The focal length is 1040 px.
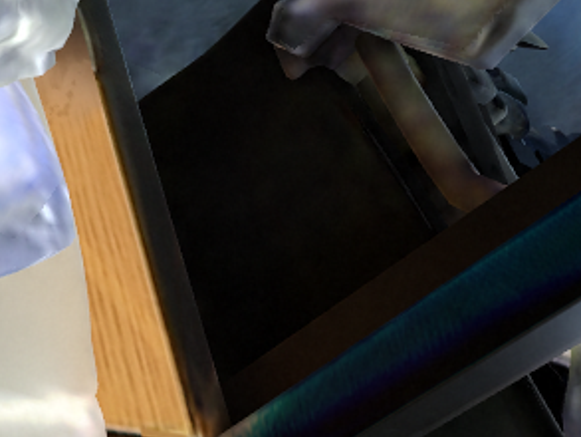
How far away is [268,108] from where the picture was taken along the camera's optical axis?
15.29 inches

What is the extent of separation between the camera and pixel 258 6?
1.369 feet

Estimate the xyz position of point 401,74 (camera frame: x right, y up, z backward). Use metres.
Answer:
(0.037, 0.049, -0.358)

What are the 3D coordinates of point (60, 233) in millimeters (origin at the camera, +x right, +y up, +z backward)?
(-29, -2, -128)

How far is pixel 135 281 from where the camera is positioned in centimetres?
31.4

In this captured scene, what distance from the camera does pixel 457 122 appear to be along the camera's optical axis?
381mm

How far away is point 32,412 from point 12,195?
83mm

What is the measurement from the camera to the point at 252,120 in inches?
15.46

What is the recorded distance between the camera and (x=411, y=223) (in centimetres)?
33.8

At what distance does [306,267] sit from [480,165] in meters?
0.070

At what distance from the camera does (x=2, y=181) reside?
0.125 m

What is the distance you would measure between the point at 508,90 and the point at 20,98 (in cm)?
40.0

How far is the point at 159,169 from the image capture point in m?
0.424

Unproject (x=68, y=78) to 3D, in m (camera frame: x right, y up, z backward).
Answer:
(-0.076, 0.048, -0.350)

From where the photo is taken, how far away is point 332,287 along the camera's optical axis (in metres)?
0.355
